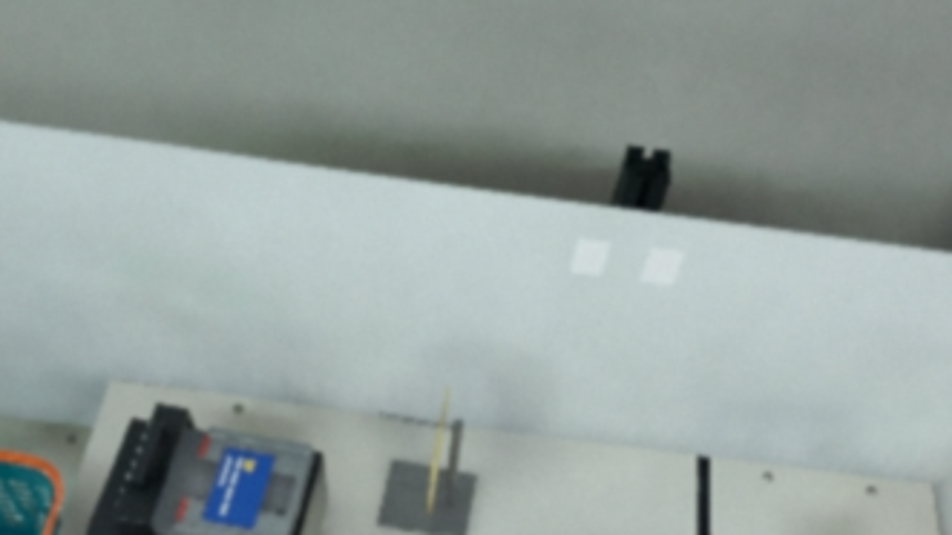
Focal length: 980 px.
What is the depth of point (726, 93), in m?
1.845
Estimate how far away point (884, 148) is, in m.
1.925
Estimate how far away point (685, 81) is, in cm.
183.0
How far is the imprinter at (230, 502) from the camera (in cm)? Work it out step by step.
Physical size ≈ 17.4 cm
Edge pixels: (129, 471), (295, 523)
Apparent size = sqrt((295 - 129)^2 + (523 - 471)^2) = 174 px
Distance = focal length * physical size / apparent size = 980 * 17.4 / 174 = 98.0 cm
